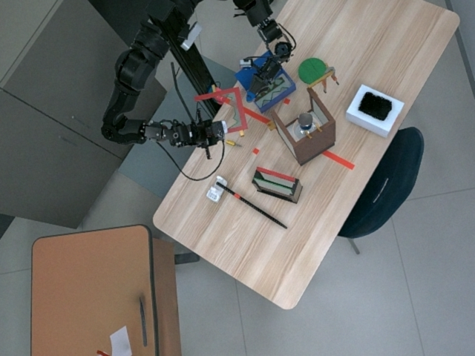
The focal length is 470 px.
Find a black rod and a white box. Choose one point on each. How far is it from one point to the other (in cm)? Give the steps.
Black rod: at (249, 203), depth ≈ 164.9 cm
White box: at (357, 118), depth ≈ 159.5 cm
Gap across the image ≈ 46.5 cm
Depth gap = 164.9 - 159.5 = 5.4 cm
Distance = √(gap across the image² + depth gap²) = √(46.5² + 5.4²) = 46.8 cm
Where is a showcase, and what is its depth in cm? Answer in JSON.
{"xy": [314, 149], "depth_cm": 156.5}
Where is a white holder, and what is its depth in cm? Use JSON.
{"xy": [217, 191], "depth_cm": 167.0}
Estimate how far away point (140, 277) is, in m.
1.672
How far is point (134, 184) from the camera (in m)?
2.566
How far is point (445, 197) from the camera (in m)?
2.227
